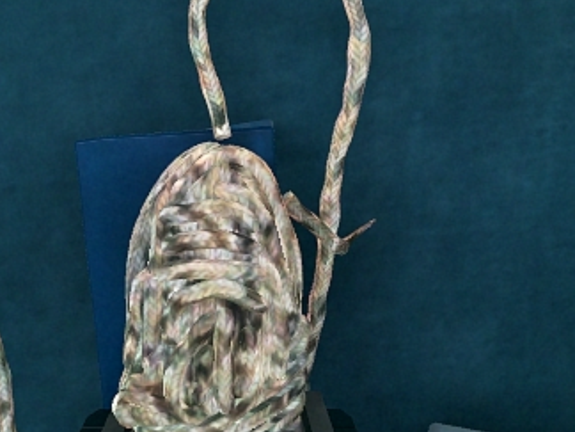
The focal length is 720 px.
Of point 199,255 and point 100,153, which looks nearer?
point 199,255

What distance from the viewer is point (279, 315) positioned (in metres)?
0.158

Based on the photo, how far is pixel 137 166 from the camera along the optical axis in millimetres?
181

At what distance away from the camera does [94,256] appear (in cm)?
18.3

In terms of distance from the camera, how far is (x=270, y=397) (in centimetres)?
16.1

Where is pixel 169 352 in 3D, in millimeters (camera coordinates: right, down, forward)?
(-25, 29, 152)

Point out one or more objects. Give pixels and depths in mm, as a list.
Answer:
- beige braided rope [229,272]: 150 mm

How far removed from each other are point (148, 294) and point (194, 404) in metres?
0.027

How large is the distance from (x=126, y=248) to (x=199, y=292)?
0.141 feet

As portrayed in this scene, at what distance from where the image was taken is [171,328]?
150 millimetres

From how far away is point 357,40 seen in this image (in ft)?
0.531

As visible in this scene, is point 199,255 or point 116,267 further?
point 116,267

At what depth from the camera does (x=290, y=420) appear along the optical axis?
16.5 cm

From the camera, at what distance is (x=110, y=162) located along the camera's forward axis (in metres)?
0.180

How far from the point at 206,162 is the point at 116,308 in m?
0.057

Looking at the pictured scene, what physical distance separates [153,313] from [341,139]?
5.9 cm

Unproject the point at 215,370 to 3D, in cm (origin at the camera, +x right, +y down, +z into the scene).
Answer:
(-1.5, 3.3, 15.3)
